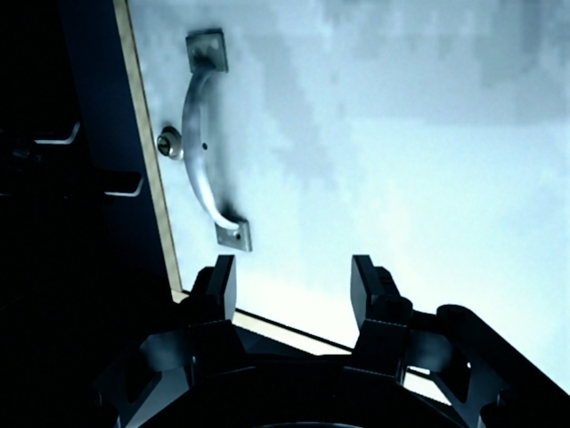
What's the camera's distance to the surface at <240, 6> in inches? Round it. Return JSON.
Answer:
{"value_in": 11}
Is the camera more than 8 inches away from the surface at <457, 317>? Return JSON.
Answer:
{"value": false}
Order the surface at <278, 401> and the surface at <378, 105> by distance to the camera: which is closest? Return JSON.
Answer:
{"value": "surface at <278, 401>"}
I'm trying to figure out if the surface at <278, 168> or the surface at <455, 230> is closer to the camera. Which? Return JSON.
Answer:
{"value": "surface at <455, 230>"}
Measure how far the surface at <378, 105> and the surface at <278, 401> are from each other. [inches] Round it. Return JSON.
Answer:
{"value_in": 6}
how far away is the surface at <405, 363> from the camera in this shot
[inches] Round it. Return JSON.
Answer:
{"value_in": 7}
